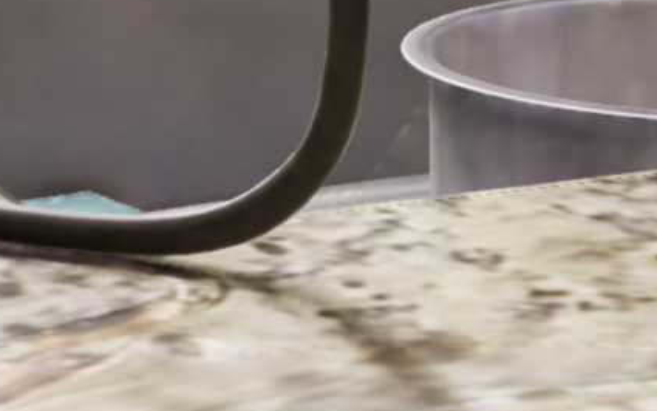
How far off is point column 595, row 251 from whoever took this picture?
approx. 35.5 cm
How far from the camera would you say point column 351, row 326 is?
approx. 31.9 cm
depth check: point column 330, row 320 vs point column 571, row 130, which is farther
point column 571, row 130
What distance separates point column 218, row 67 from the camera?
approx. 93.2 cm
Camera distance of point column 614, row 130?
approx. 53.5 cm
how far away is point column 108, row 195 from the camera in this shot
approx. 92.2 cm
